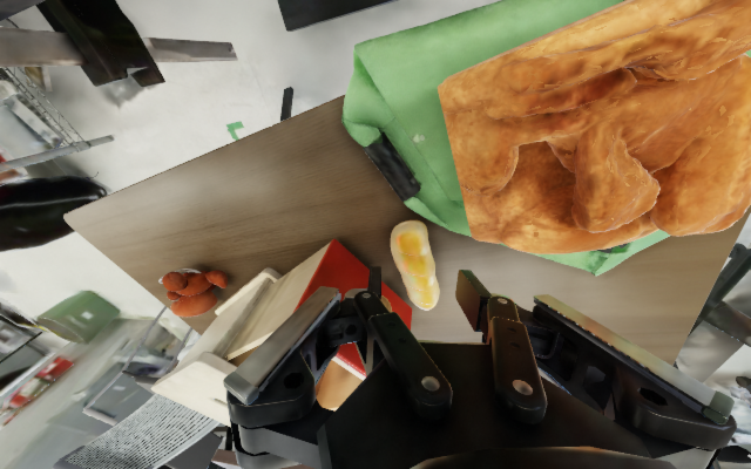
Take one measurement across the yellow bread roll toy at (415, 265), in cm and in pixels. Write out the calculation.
Physical span ≈ 3.1 cm
Opposite edges: (399, 269), (434, 261)
Span in the image = √((434 − 399)² + (269 − 261)²) = 36 px
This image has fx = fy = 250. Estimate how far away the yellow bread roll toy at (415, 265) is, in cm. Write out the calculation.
Distance = focal length × physical span ÷ span in the image = 250 × 3.1 ÷ 36 = 21.5 cm
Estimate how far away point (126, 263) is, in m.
0.335
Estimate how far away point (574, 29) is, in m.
0.080
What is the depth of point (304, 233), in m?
0.243
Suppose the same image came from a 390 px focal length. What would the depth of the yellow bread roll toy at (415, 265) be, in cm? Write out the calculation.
Distance = focal length × physical span ÷ span in the image = 390 × 3.1 ÷ 36 = 33.6 cm
